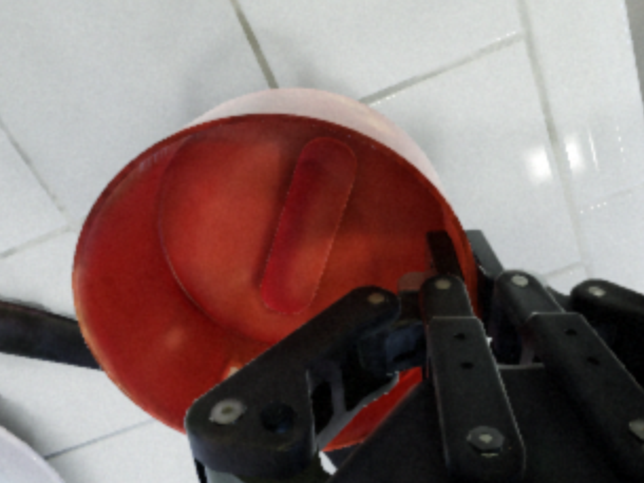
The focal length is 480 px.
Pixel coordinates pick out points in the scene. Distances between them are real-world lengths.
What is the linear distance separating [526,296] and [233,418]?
2.95 inches

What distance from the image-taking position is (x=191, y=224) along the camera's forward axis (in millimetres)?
201

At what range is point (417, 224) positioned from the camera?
7.58 inches

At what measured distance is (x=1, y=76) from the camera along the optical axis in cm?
21.3

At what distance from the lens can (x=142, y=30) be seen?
20.1 cm

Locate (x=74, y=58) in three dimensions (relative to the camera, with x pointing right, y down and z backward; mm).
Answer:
(-95, -74, -207)

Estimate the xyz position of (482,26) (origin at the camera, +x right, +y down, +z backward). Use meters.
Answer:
(0.067, -0.087, -0.187)

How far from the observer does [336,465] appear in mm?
242

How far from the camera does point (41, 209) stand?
9.24 inches

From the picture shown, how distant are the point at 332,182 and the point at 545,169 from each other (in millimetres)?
101

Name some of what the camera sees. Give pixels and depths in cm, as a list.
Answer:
- black cooking utensil [17,327]: 25.0 cm

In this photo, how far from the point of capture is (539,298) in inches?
4.48

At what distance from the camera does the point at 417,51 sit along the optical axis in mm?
193
